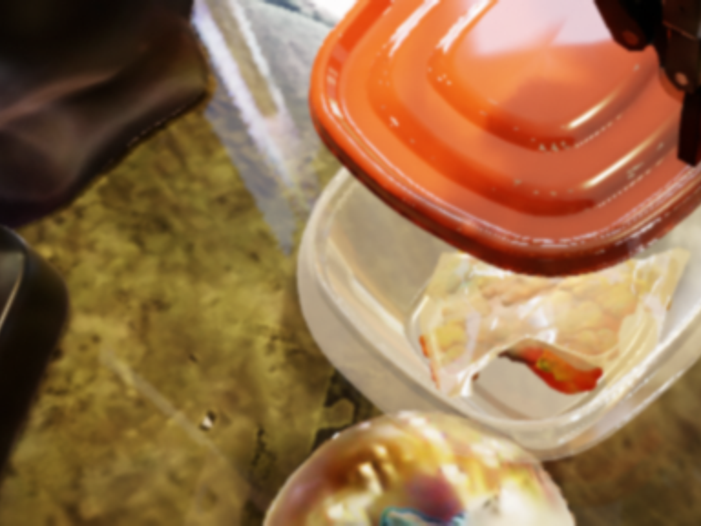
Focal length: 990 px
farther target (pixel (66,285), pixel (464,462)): Pixel (66,285)
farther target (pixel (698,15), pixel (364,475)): Pixel (364,475)
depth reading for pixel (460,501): 15.9 inches
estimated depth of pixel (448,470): 15.8 inches
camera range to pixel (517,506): 15.3 inches
